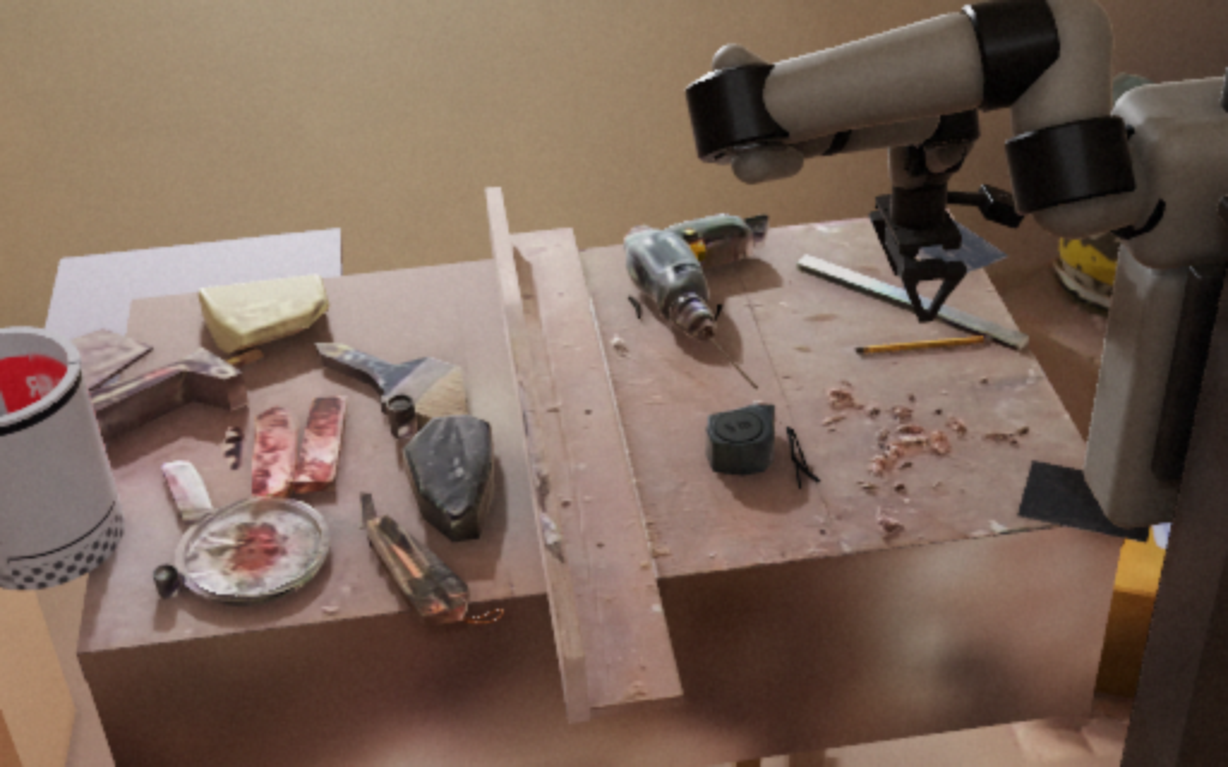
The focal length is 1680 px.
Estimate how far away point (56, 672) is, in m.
2.51
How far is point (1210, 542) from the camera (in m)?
1.43
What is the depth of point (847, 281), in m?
2.04
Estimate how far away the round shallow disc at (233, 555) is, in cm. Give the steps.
Physical span ~ 15.2 cm
Edges: (177, 570), (328, 532)
Span in pixels = sqrt((328 - 177)**2 + (570 - 532)**2) = 156 px
Depth = focal length * physical span / span in pixels = 1680 * 15.2 / 156 = 163.7 cm
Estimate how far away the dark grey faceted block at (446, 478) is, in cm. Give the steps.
Physical span ~ 8.9 cm
Edges: (407, 478), (493, 478)
Span in pixels = 493 - 407 = 86 px
Depth = focal length * physical span / span in pixels = 1680 * 8.9 / 86 = 173.9 cm
